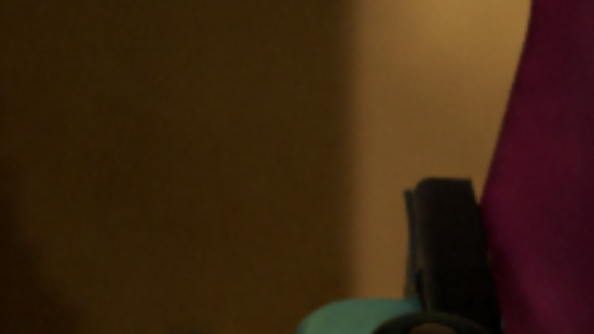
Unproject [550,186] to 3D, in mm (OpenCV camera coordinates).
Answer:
(27, 2, 157)

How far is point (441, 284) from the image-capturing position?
0.463 feet

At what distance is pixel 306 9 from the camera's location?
13.97 inches

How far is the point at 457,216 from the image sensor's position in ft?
0.511

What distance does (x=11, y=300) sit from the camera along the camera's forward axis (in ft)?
1.302

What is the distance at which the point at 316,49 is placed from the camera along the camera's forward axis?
35.8 centimetres

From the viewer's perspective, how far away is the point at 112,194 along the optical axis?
1.250 ft

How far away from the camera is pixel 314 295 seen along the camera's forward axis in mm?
379

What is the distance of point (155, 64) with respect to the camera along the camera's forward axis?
1.204 feet

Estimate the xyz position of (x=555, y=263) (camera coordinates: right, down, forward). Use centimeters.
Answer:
(2.8, 1.1, 16.0)

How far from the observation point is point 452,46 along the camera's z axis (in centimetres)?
35.1
